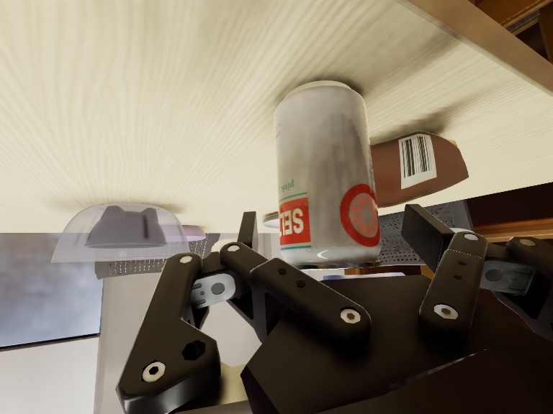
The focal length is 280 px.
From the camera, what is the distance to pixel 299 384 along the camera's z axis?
6.4 cm

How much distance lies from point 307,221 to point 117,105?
5.45 inches

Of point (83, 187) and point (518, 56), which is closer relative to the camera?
point (518, 56)

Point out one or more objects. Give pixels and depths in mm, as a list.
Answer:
- seltzer can (336, 117): 146 mm
- translucent bowl (134, 236): 390 mm

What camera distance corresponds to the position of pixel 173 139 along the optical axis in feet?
0.728

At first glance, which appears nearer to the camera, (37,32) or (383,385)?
(383,385)

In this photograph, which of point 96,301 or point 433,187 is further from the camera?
point 96,301

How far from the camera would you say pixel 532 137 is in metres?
0.255

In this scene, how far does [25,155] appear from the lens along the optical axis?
0.240 meters

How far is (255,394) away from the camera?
64 mm

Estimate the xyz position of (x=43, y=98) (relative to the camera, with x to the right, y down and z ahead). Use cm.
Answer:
(-13.6, -6.3, 16.1)

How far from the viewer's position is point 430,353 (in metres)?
0.069

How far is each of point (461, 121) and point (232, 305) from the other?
0.220m

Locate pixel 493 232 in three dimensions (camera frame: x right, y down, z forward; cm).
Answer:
(54.9, 6.5, 69.8)

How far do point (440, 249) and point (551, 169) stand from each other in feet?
1.269

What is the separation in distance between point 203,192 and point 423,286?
0.344 meters

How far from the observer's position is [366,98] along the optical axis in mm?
178

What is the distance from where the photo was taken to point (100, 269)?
93.2 centimetres
